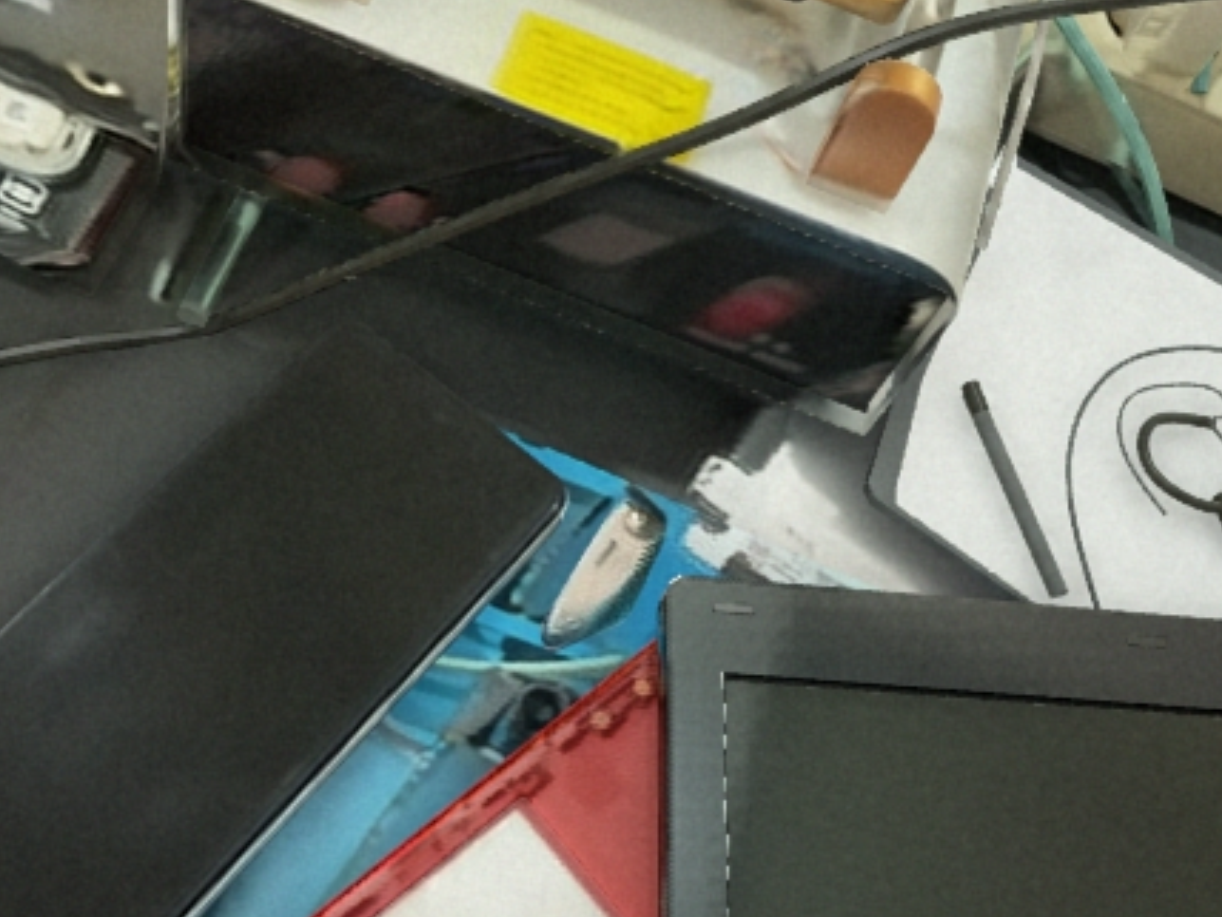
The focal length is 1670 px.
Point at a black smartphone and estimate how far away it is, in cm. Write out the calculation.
Position in the image: (123, 747)
Opposite edges: (89, 546), (334, 771)
Size in pixels = √((334 - 89)² + (771 - 546)²) = 333 px
Real size ≈ 7.7 cm
Depth = focal length · real size / size in pixels = 1670 · 7.7 / 333 = 38.6 cm
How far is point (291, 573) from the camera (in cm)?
39.0
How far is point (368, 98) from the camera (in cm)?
39.6
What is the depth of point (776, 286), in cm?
41.2
